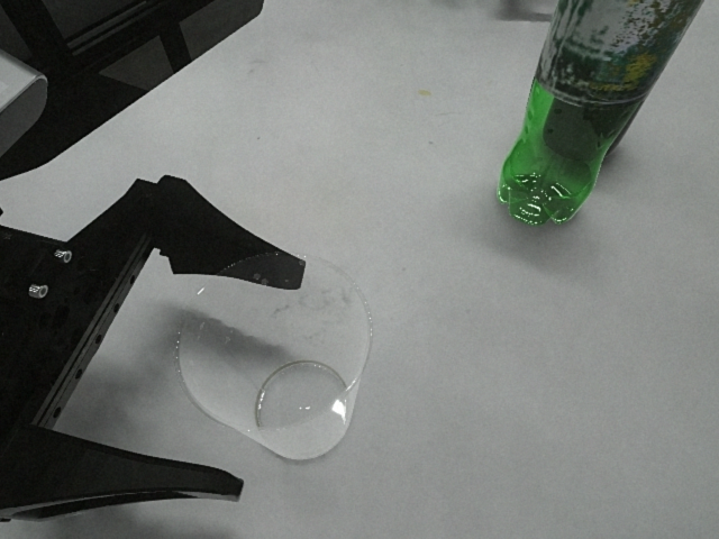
In this image, the depth of the transparent cup at pixel (290, 390) is roughly 23.9 cm.
The green soda bottle at pixel (565, 100) is farther from the camera than the spot at pixel (99, 482) by 10.7 cm.
The spot at pixel (698, 354) is more remote from the camera than the spot at pixel (487, 522) by 4.9 cm.
